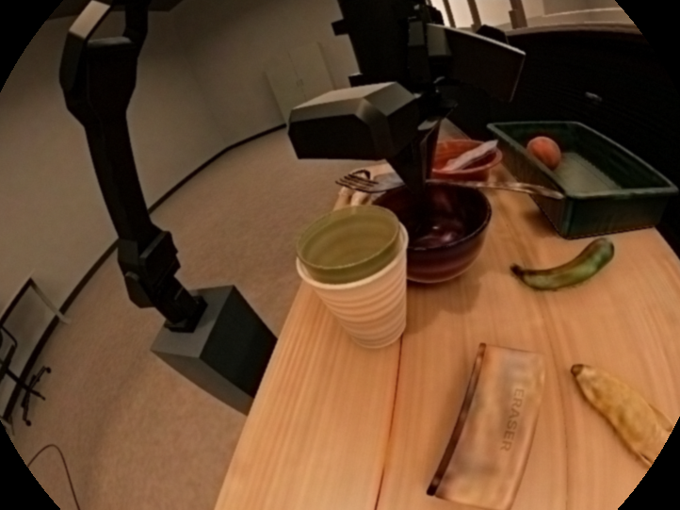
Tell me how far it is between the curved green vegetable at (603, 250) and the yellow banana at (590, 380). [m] About 0.157 m.
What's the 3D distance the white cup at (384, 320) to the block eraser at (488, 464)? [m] It comes to 0.138 m.
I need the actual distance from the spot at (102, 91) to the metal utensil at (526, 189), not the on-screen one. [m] That's roughly 0.361 m.
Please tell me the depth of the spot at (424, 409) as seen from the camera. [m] Close to 0.181 m.
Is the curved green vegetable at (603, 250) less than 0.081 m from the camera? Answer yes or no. No
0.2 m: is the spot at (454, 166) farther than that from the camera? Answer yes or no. Yes
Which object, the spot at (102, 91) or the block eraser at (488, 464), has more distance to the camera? the spot at (102, 91)
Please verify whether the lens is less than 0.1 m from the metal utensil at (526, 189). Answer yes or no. No
